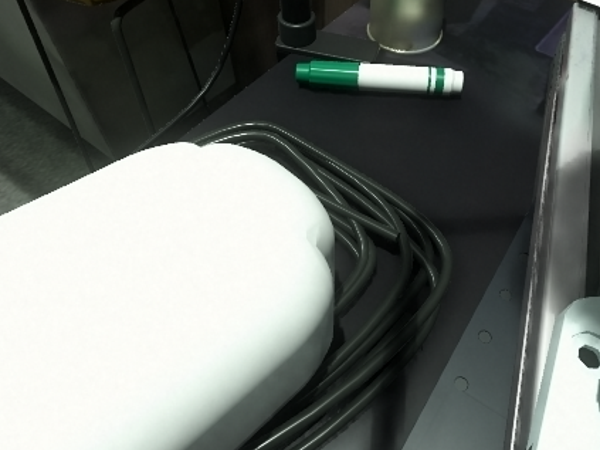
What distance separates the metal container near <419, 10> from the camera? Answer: 13.1 in
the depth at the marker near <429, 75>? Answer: 12.6 in
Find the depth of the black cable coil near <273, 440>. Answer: 8.0 in
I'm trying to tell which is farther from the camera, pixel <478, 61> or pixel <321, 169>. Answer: pixel <478, 61>
